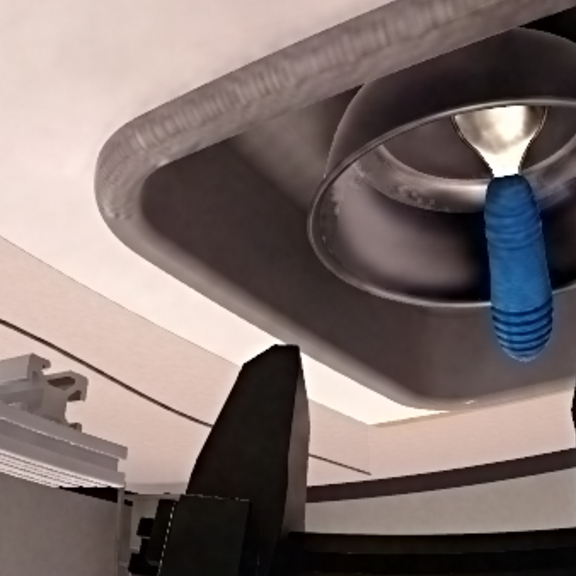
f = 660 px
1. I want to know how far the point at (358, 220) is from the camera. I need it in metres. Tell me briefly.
I'd say 0.238 meters.
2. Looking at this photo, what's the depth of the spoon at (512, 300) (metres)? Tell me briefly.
The spoon at (512, 300) sits about 0.226 meters away.
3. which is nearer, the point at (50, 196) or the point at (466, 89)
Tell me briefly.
It looks like the point at (466, 89) is nearer.
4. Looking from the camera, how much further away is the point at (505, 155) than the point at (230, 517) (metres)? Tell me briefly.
0.111 meters.
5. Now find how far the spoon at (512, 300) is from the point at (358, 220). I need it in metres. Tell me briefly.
My estimate is 0.062 meters.
